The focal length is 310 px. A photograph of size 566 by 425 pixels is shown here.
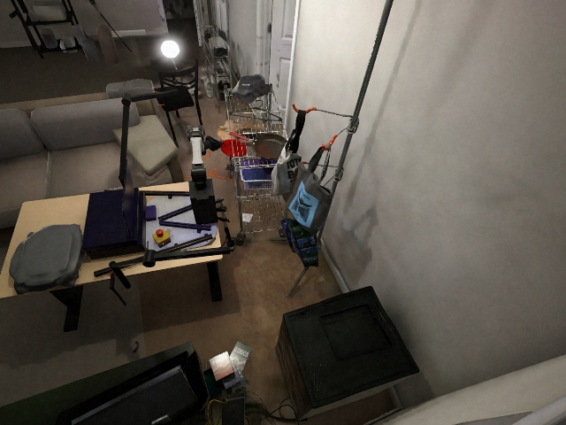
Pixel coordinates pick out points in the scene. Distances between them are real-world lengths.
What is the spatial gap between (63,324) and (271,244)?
1.681 m

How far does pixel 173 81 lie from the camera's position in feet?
6.362

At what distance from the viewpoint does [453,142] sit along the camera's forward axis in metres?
1.265

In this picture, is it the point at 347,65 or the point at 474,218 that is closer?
the point at 474,218

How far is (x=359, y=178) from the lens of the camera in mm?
1996

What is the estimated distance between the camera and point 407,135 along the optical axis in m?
1.500

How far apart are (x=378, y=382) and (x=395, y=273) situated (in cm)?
60.6

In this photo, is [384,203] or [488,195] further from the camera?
[384,203]

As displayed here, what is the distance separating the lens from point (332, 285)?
2.637 m

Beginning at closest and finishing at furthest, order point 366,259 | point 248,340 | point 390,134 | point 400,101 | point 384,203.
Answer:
point 400,101, point 390,134, point 384,203, point 366,259, point 248,340

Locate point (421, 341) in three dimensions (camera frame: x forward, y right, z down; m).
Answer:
(1.737, 0.767, 0.713)

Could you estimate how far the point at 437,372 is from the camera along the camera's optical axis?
5.402ft

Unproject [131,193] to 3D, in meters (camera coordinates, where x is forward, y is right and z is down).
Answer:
(1.894, -0.917, -0.115)

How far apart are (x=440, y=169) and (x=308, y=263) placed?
1.092 meters

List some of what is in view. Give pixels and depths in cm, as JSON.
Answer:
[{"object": "grey tote bag", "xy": [302, 204], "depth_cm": 176.1}, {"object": "dark navy box", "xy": [107, 212], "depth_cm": 189.5}, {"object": "grey metal stand", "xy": [380, 32], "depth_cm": 129.3}, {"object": "white tote bag", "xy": [284, 168], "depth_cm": 176.2}, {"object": "dark grey cap", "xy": [261, 92], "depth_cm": 248.7}, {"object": "black cabinet", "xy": [330, 372], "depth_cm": 158.6}]

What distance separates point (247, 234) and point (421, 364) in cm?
170.8

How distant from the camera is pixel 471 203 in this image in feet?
4.096

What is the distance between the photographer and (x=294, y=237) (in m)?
2.010
